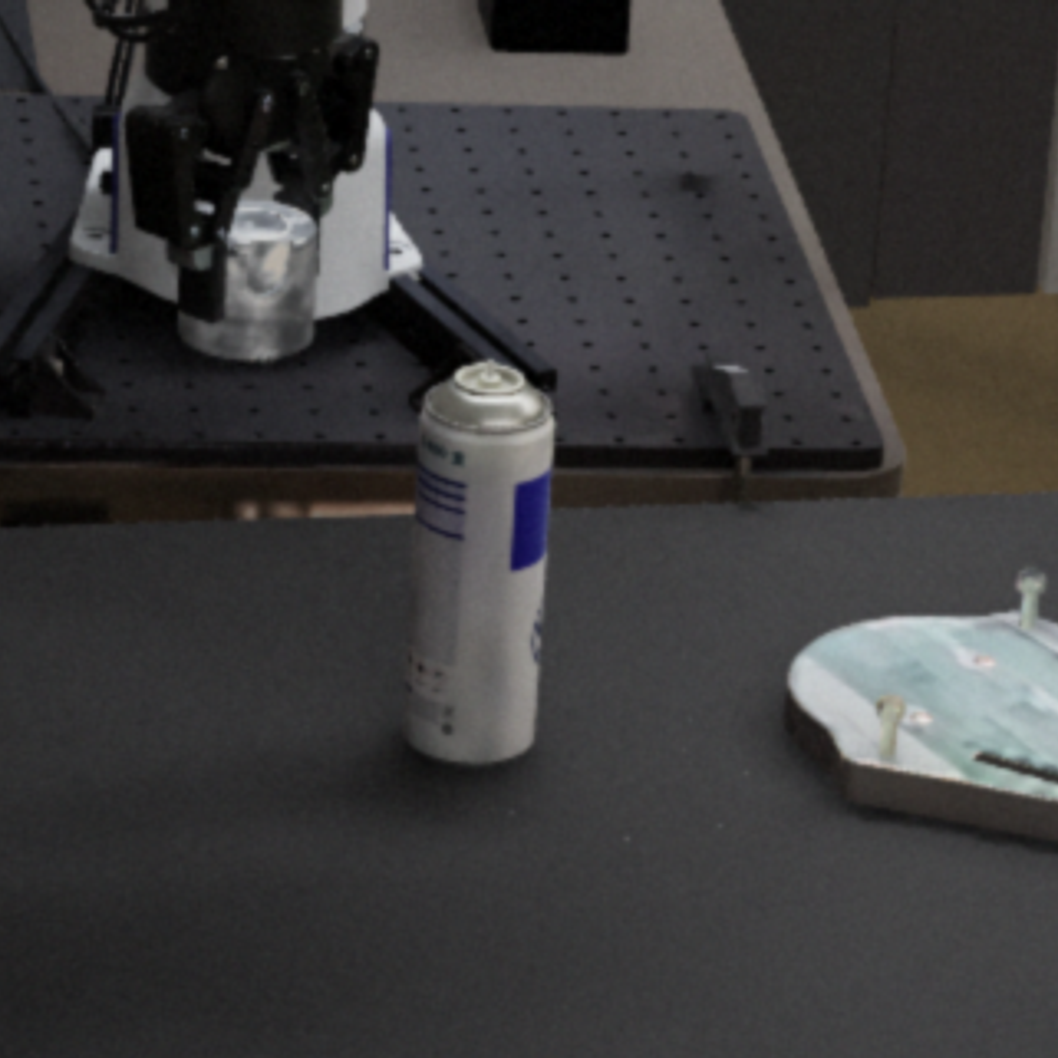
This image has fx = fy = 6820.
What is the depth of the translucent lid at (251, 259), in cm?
308.8
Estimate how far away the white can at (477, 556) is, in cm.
316.8
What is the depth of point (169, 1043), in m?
2.847
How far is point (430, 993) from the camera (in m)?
2.903
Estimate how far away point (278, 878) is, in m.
2.987
